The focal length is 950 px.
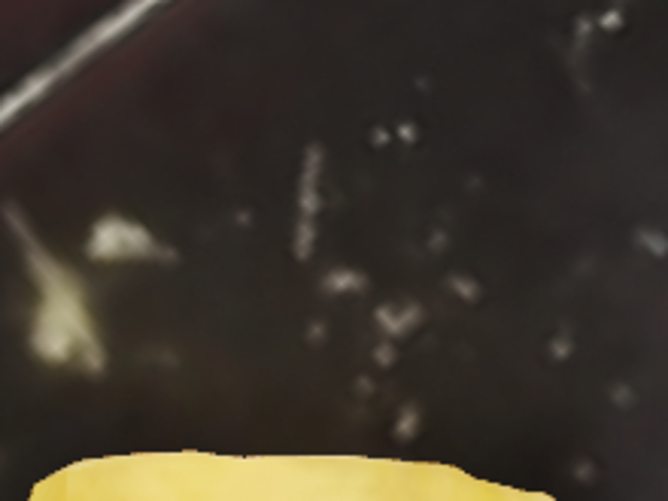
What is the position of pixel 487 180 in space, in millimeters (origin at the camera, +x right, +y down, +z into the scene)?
(22, -10, 142)

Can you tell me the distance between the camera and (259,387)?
0.13 m

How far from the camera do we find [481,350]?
13.5 cm

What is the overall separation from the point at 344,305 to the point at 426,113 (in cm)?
3.2

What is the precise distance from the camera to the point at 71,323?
0.13 meters

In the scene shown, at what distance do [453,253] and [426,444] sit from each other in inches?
1.10

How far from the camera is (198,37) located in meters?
0.15

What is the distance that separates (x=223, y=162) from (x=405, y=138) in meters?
0.03

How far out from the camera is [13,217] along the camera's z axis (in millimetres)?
136

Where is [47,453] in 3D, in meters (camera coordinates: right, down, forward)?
(-0.040, 0.028, 0.127)

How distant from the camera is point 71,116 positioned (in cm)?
14.1

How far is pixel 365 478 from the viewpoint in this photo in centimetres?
8.2

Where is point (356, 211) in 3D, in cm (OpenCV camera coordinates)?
(0.3, -0.5, 14.0)

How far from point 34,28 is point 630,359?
0.10 metres

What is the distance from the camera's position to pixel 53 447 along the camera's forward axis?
5.01 inches

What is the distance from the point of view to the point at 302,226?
13.8cm
